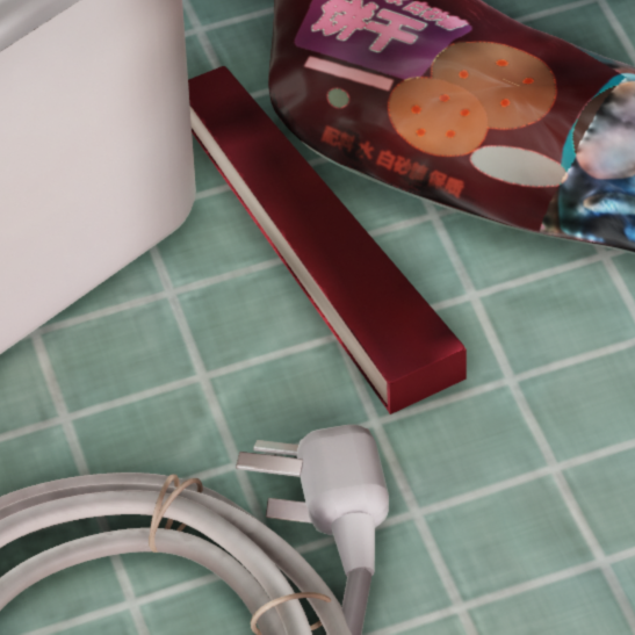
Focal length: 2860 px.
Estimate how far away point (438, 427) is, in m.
0.945
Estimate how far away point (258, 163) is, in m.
0.998
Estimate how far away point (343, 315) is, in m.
0.954
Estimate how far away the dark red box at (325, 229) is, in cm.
102.1
